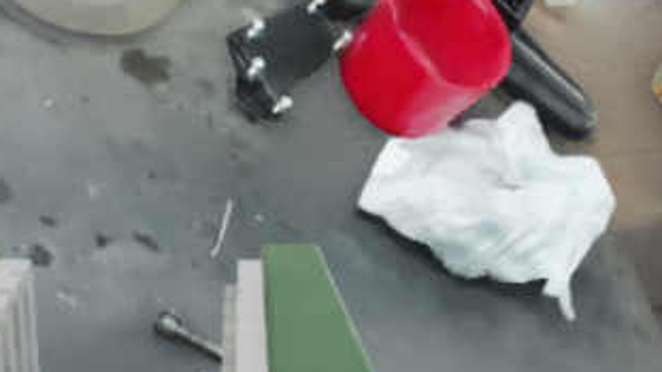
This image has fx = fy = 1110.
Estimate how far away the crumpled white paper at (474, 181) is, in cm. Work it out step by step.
Actual size ~ 8.3 cm
Opposite edges: (385, 145), (599, 233)
Size in pixels = sqrt((599 - 385)**2 + (233 - 145)**2) = 231 px
Depth = focal length * actual size / size in pixels = 1110 * 8.3 / 231 = 39.9 cm
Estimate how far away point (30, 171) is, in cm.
33.9
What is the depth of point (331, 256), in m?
0.379
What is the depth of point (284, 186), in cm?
38.2
